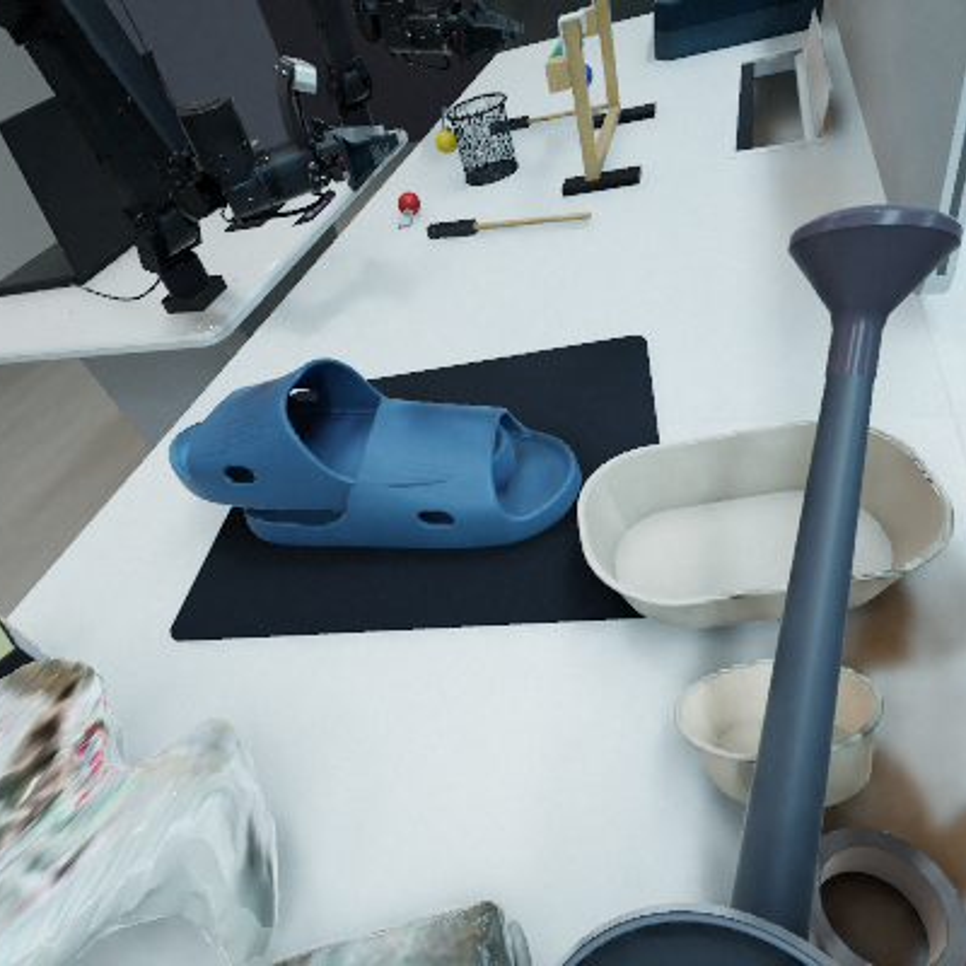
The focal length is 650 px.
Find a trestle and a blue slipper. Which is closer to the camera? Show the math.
Trestle: at (614, 179), depth ≈ 83.1 cm
Blue slipper: at (431, 489), depth ≈ 44.4 cm
Depths: 44.4 < 83.1
Closer: blue slipper
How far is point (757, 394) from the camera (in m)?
0.50
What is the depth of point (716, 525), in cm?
41.3
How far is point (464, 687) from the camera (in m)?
0.39
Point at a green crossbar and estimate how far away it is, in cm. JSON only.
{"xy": [590, 22], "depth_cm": 92.3}
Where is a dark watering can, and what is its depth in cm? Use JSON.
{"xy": [805, 679], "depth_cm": 22.7}
